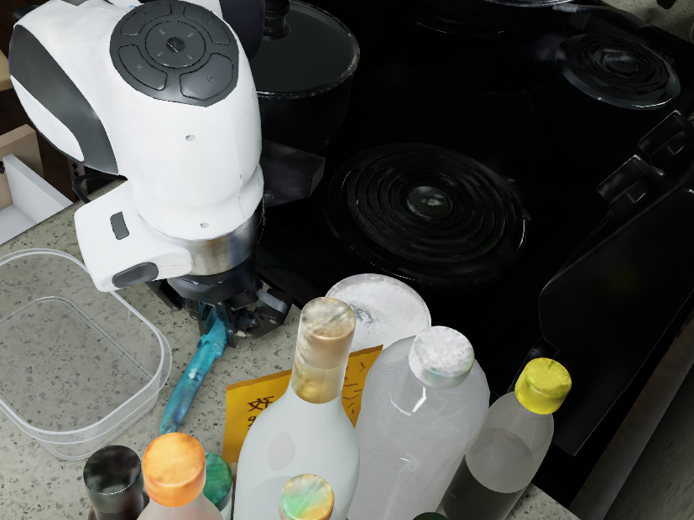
Of the clear rectangular container at pixel <90, 403> and the frying pan at pixel <466, 13>, the more remote from the camera is the frying pan.
Of the surface at <612, 54> and the surface at <305, 195>, the more remote from the camera is the surface at <612, 54>.
Of the surface at <411, 96> and the surface at <362, 309>, the more remote from the camera is the surface at <411, 96>.
Of the surface at <516, 273> and the surface at <333, 356>, the more remote from the camera is the surface at <516, 273>.
The surface at <198, 154> has a depth from the camera of 0.432 m.
Going straight from the clear rectangular container at pixel <90, 403> to the frying pan at pixel <466, 13> covers 0.704 m.
In the real scene, the surface at <333, 356> and the surface at <198, 154> are separated by 0.141 m, point to point.
